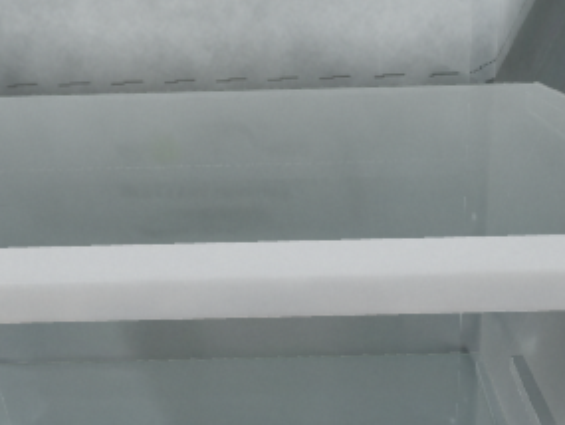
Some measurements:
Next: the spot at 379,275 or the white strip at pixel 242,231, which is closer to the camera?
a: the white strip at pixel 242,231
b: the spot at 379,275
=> b
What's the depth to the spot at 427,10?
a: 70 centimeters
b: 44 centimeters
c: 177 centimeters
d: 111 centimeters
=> b
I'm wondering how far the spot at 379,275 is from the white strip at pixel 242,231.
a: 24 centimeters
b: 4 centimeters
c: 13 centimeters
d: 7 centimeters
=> b
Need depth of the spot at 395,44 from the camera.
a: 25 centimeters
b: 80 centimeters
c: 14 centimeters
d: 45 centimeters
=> d
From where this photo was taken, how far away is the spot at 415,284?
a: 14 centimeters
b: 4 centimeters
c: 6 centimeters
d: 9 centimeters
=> d
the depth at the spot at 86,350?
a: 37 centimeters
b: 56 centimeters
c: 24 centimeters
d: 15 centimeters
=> b
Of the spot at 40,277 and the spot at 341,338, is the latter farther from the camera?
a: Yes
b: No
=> a
